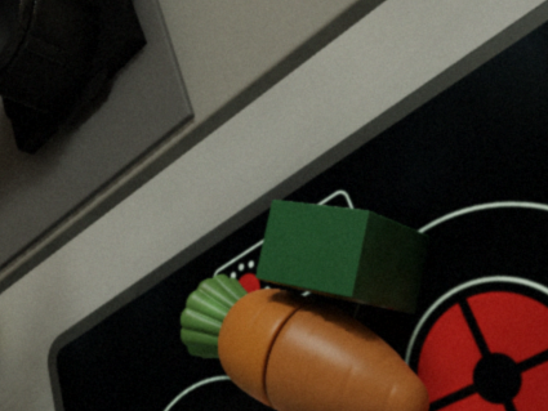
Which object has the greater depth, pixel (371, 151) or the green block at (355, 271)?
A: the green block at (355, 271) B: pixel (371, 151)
B
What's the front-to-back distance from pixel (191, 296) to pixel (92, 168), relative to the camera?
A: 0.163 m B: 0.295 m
B
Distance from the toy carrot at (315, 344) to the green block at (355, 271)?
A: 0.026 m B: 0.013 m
A
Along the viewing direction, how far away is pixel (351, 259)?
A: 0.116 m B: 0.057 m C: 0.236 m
C
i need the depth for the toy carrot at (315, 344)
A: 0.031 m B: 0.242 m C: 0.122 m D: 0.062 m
B
